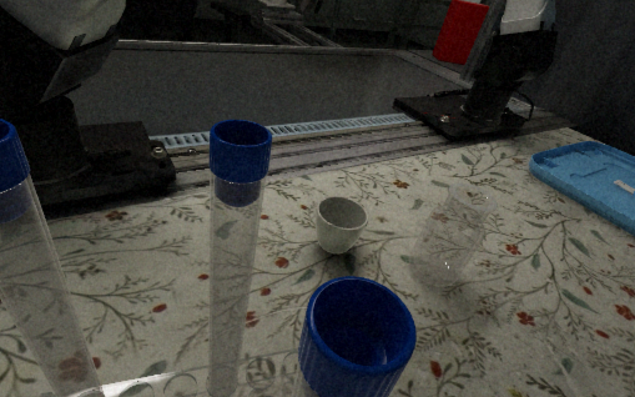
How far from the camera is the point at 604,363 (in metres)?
0.255

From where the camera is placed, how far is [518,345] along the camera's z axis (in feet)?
0.832

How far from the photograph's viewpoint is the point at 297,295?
9.88 inches

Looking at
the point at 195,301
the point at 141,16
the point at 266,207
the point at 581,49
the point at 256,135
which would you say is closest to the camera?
the point at 256,135

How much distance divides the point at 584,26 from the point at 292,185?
2.424 feet

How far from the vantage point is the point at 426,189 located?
0.411m

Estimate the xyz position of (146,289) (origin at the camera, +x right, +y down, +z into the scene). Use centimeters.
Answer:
(-12.0, 6.3, 23.0)

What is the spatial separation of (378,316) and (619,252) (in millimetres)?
453

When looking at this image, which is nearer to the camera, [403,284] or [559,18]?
[403,284]

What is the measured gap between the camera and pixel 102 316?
208mm

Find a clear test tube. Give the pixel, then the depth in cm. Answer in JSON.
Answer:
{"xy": [228, 292], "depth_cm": 11.1}

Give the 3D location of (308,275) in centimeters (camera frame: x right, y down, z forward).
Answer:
(-0.8, 6.2, 26.8)

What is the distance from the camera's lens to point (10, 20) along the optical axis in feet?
0.595

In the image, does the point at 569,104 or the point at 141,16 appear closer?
the point at 569,104

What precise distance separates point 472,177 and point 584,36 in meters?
0.517

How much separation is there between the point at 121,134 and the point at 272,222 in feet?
0.680

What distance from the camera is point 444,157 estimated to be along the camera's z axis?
0.491 metres

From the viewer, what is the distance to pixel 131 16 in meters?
1.461
